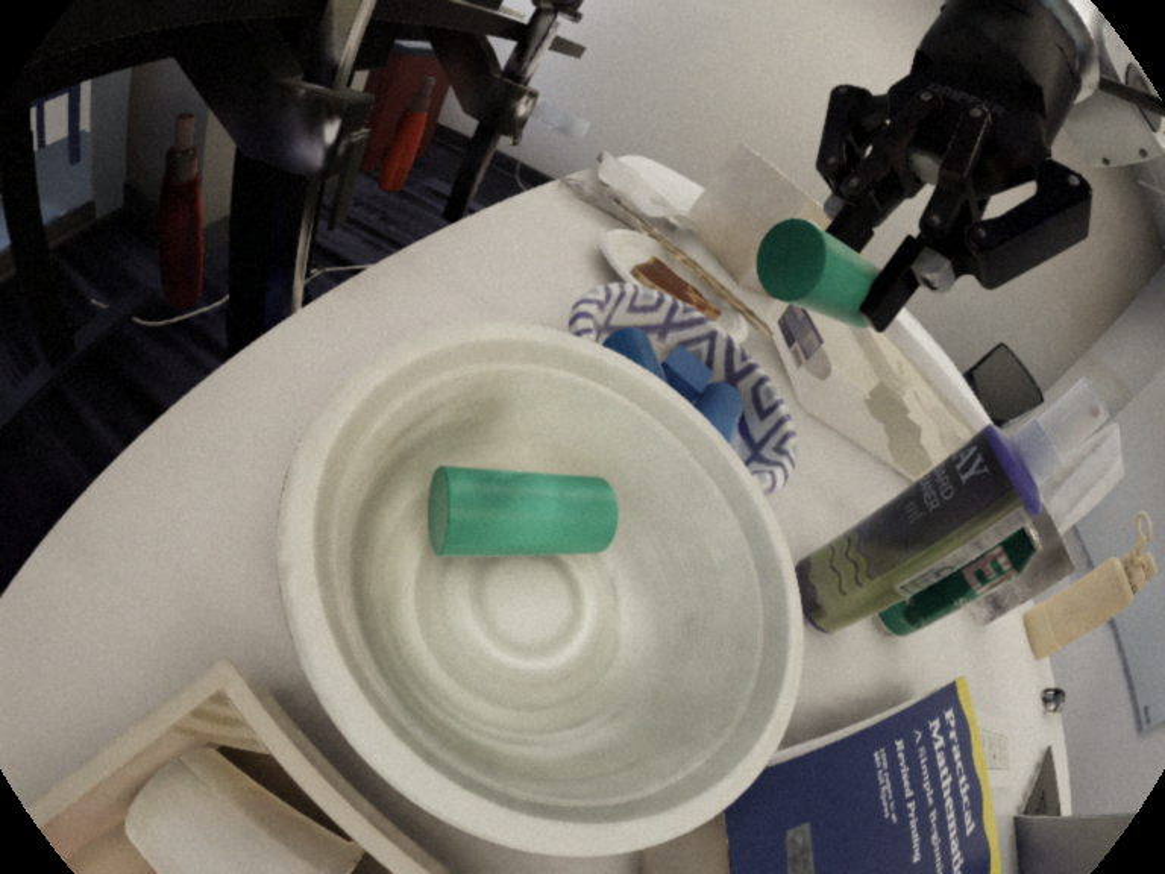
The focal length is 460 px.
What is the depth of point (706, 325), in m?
0.29
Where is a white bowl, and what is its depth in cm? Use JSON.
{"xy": [704, 695], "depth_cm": 12.7}
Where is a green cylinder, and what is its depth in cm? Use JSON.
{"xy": [815, 266], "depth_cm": 12.5}
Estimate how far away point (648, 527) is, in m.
0.18
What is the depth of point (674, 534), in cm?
17.5
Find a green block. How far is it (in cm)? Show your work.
Position in the image: (563, 527)
Edges: (427, 511), (617, 511)
Apparent size = 617 - 427 = 190 px
Real size: about 6.4 cm
Distance from the camera = focal length * real size / apparent size = 460 * 6.4 / 190 = 15.5 cm
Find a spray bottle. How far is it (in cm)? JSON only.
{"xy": [995, 499], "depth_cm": 14.0}
